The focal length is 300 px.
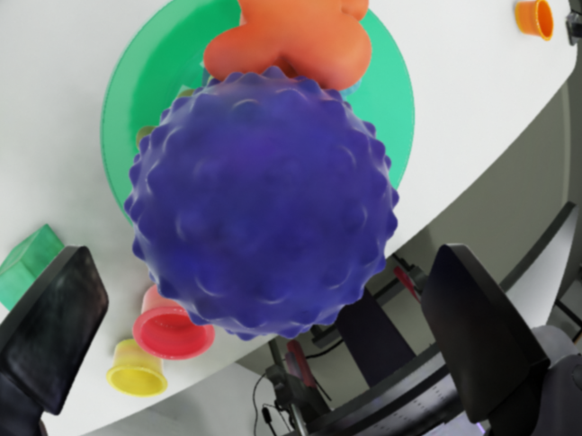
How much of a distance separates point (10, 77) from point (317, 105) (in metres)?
0.222

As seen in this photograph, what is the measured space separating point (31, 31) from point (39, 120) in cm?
6.6

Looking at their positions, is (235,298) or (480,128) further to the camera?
(480,128)

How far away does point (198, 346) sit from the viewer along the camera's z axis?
0.232 meters

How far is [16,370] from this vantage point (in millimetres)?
30

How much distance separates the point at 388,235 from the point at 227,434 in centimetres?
110.4

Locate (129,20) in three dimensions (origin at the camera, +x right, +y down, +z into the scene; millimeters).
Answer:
(-102, -127, 138)

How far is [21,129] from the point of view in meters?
0.141

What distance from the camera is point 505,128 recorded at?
27.6 centimetres

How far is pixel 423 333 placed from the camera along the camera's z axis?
1679 millimetres

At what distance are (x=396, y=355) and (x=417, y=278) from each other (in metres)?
0.127

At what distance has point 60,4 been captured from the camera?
11.4 cm

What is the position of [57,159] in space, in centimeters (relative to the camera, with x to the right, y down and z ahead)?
(-16.8, -4.1, 16.2)

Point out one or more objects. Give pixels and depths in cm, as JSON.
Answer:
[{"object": "yellow cup", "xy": [148, 381], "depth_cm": 26.2}, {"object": "purple ball", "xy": [206, 204], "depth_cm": 5.5}, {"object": "small orange cup", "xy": [541, 19], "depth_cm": 20.1}]

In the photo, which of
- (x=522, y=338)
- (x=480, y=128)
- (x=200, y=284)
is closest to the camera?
(x=522, y=338)

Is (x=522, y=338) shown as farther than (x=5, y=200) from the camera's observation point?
No

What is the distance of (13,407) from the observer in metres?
0.028

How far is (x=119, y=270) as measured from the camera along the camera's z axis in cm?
21.8
